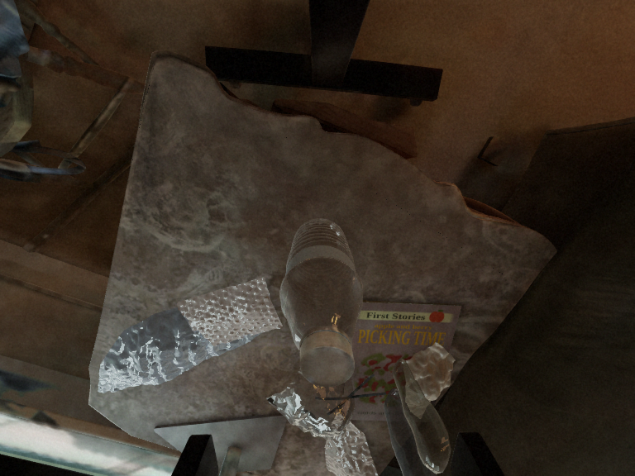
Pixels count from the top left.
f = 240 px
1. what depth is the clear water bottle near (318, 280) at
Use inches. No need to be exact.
6 in.
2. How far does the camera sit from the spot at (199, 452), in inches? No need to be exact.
3 in.
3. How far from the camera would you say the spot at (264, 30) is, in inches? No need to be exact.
28 in.
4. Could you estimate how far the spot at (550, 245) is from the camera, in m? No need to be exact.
0.32 m.
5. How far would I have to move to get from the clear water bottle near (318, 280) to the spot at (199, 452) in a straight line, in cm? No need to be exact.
10 cm.
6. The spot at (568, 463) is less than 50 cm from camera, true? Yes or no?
Yes.
